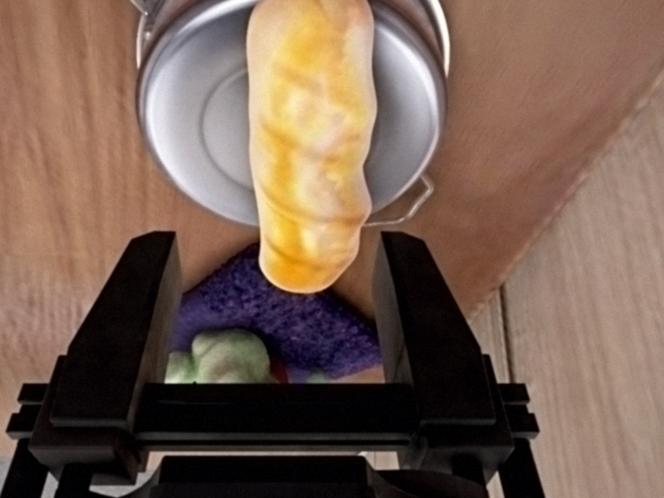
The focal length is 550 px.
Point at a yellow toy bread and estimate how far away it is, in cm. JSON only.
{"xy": [301, 83], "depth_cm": 11.4}
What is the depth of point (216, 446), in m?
0.11
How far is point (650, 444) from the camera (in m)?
0.17
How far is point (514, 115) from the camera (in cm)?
19.1
